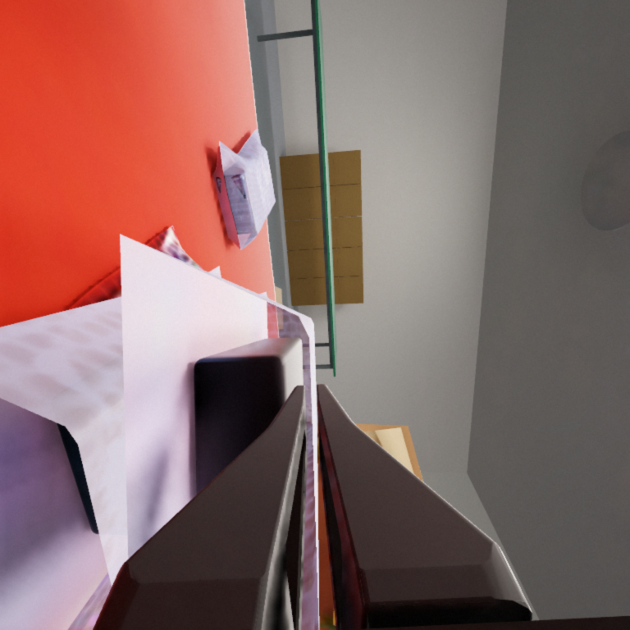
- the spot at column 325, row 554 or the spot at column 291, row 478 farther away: The spot at column 325, row 554
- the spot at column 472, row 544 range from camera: 4.1 centimetres
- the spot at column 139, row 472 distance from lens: 8.4 centimetres
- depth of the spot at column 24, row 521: 11.9 centimetres
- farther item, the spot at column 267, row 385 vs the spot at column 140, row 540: The spot at column 267, row 385
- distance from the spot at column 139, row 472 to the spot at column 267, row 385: 4.6 centimetres
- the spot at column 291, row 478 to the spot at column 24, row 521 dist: 12.5 centimetres
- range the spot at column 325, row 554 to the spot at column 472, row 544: 52.0 centimetres
